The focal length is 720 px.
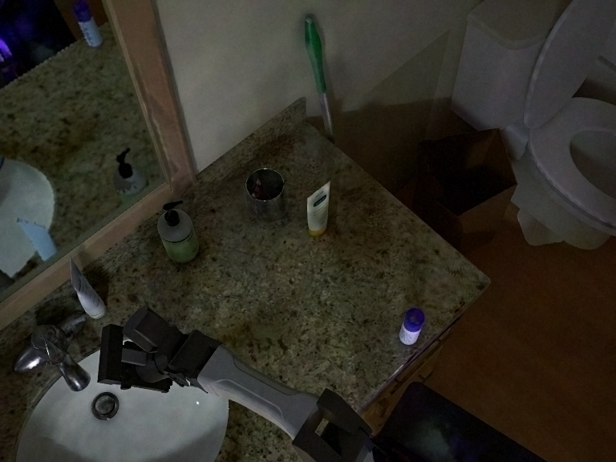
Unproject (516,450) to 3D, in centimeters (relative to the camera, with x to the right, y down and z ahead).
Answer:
(41.4, 43.5, 143.0)

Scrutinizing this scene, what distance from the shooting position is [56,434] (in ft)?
4.83

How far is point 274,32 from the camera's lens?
4.479ft

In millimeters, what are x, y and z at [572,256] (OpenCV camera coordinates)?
(896, 86, 2446)

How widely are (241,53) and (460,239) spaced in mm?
1215

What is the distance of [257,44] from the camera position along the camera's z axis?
4.437 ft

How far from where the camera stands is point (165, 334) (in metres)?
1.11

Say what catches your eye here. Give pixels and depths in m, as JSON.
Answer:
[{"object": "pump bottle", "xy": [177, 244], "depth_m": 1.415}, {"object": "toilet lid", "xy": [585, 17], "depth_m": 1.935}, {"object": "faucet", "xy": [77, 383], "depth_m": 1.307}, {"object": "metal cup", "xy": [270, 211], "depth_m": 1.473}, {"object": "white lotion tube", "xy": [320, 207], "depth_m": 1.438}]

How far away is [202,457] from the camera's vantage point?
1398 mm

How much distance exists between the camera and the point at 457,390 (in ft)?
7.32

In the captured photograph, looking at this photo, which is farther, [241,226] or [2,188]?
[241,226]

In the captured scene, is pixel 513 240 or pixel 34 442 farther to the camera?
pixel 513 240

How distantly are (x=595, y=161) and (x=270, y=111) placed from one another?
133.2cm

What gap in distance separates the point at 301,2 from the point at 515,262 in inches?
54.94

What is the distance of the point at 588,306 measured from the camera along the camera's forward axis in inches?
92.90

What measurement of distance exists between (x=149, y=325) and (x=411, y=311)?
1.584 ft

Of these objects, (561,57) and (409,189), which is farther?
(409,189)

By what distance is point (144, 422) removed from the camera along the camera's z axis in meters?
1.49
